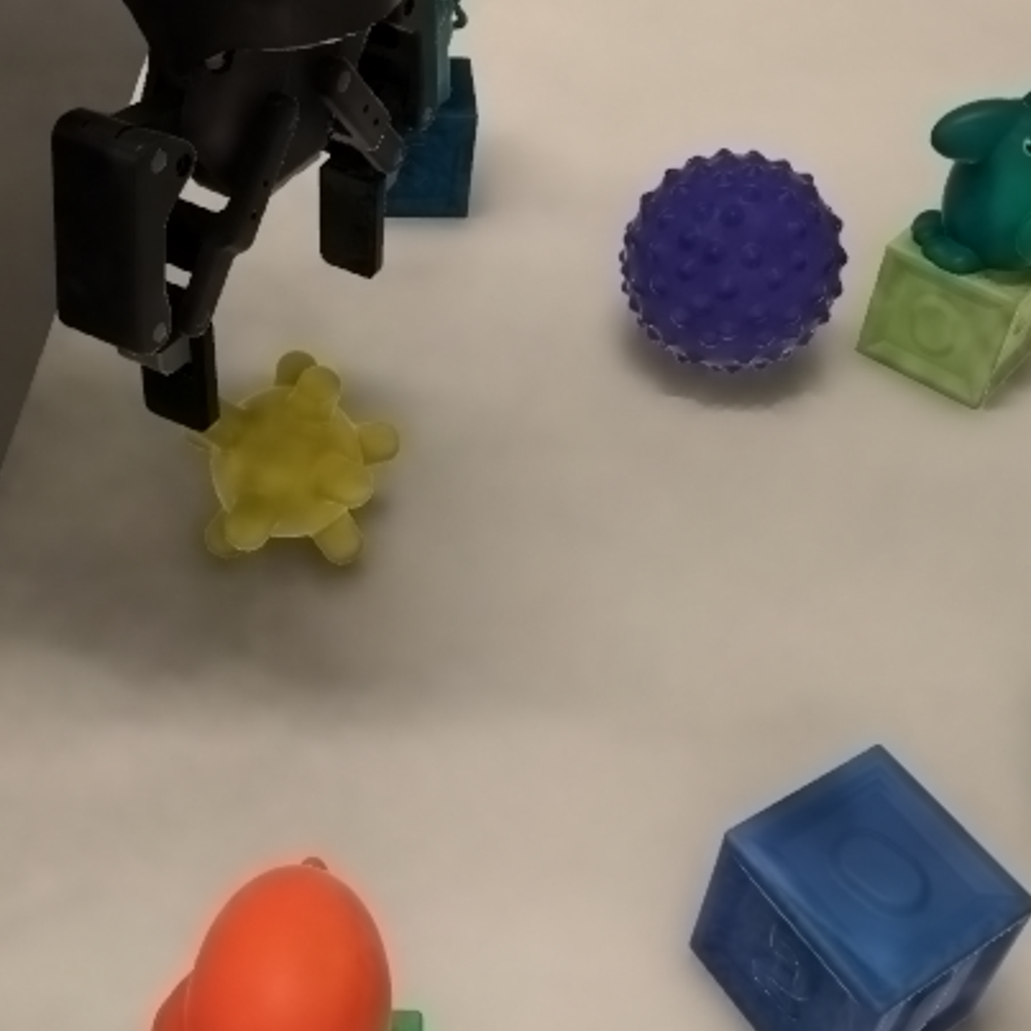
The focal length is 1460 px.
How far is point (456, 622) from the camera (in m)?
0.475
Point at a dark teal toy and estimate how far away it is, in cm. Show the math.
Location: (1004, 154)
Opposite edges: (1000, 97), (1000, 271)
Size in the image = 271 - 97 = 174 px
True size: about 6.6 cm
Depth = focal length * true size / size in the image = 1460 * 6.6 / 174 = 55.4 cm
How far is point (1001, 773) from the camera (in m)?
0.440
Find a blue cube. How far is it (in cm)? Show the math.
Location: (822, 889)
Opposite edges: (739, 1008), (966, 830)
Size in the image = sqrt((966 - 739)^2 + (1008 - 830)^2) = 288 px
True size: about 7.4 cm
Depth = focal length * true size / size in the image = 1460 * 7.4 / 288 = 37.5 cm
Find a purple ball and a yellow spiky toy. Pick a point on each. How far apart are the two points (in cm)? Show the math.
Purple ball: at (755, 285), depth: about 53.1 cm
Yellow spiky toy: at (272, 443), depth: about 46.0 cm
Gap across the image: about 17.6 cm
Depth gap = 53.1 - 46.0 = 7.1 cm
Straight-line distance = sqrt(gap across the image^2 + depth gap^2) = sqrt(17.6^2 + 7.1^2) = 19.0 cm
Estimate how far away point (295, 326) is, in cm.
59.2
